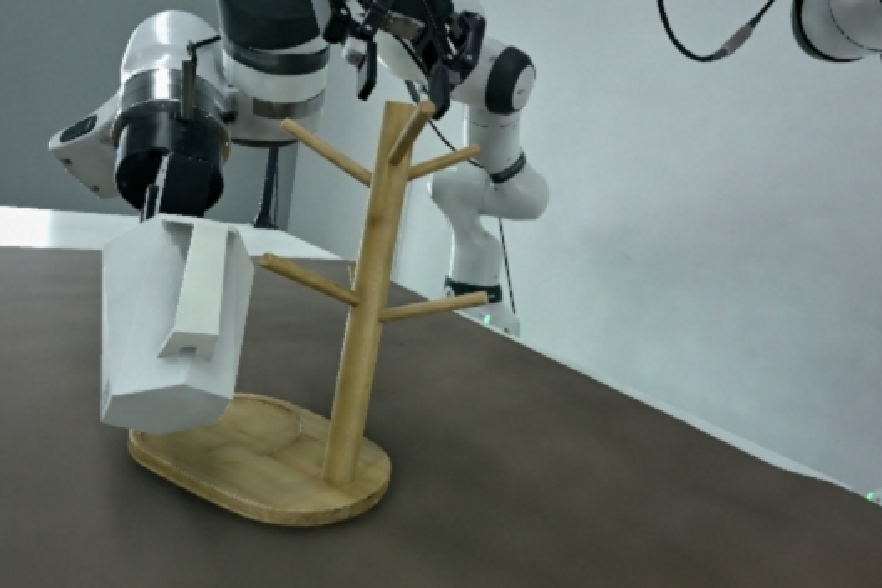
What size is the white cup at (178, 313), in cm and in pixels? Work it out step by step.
Physical span ≈ 12.3 cm
Endpoints: (178, 216), (178, 430)
Span in pixels = 430 - 216 = 214 px
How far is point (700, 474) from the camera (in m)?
0.575
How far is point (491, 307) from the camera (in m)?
1.196
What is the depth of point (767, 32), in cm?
127.4
